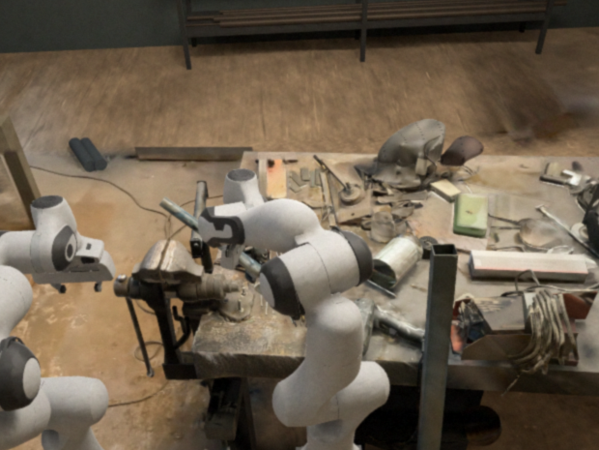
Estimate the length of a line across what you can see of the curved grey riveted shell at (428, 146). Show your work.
Physical size ≈ 35.6 cm
Edges: (386, 140), (478, 155)
Size in the image = sqrt((478 - 386)^2 + (155 - 140)^2) = 93 px
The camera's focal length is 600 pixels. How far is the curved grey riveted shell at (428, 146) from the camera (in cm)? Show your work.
Depth = focal length * physical size / size in the image = 600 * 35.6 / 93 = 229.7 cm
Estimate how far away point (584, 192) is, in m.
2.191
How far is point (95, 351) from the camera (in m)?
2.913
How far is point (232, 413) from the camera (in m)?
1.965
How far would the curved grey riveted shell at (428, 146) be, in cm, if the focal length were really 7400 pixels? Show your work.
Depth = focal length * physical size / size in the image = 7400 * 35.6 / 93 = 2832.7 cm
